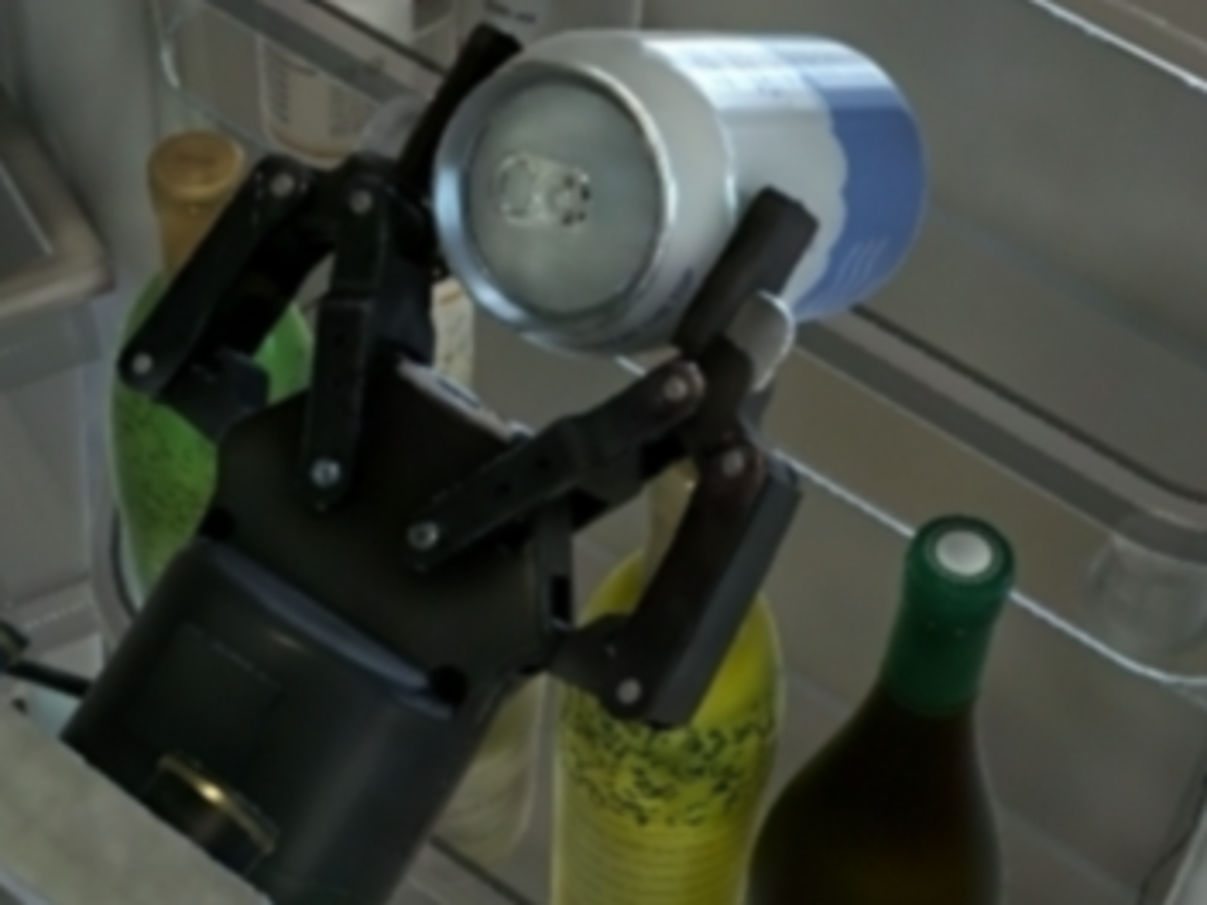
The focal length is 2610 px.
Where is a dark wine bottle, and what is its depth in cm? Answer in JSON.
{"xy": [855, 845], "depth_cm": 72.6}
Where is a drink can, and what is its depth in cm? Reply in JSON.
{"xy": [642, 221], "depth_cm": 50.4}
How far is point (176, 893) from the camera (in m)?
0.428
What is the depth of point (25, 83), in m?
1.200
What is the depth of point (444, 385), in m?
0.523
